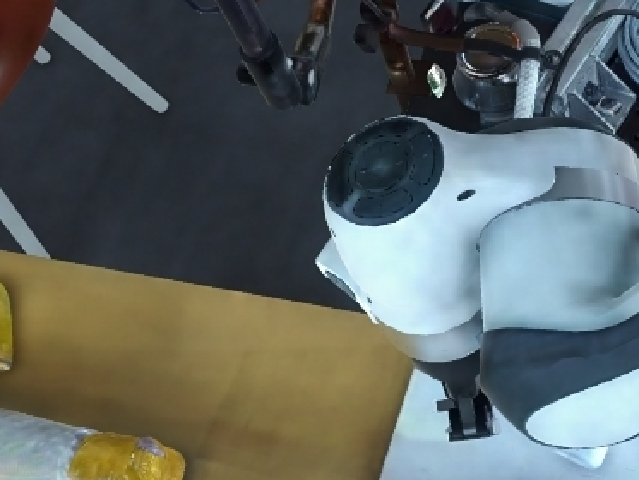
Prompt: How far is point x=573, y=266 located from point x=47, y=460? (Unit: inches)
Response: It's about 21.9 inches.

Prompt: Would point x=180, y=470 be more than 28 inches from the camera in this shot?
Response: yes

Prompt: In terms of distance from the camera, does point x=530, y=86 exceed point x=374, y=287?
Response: yes

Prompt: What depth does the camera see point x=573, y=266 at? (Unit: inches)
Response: It's 20.4 inches away.

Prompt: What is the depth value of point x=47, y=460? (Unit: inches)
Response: It's 34.9 inches away.

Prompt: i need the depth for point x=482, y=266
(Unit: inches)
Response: Its depth is about 22.3 inches.

